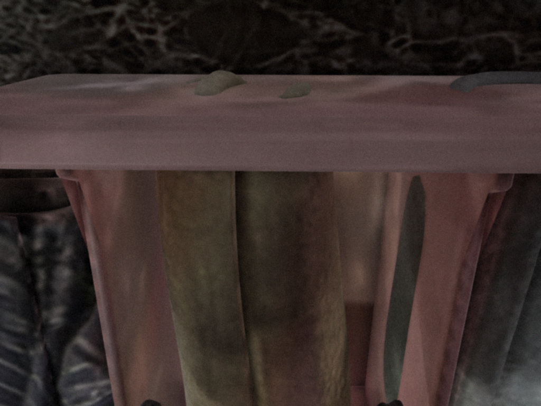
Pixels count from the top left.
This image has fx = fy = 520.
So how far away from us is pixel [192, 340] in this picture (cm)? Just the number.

9.9

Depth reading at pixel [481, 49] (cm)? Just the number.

13.4

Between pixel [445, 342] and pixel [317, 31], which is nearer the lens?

pixel [445, 342]

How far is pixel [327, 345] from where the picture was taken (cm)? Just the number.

11.0

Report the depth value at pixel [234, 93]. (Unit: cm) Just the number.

10.1

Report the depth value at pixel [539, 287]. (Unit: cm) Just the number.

9.0

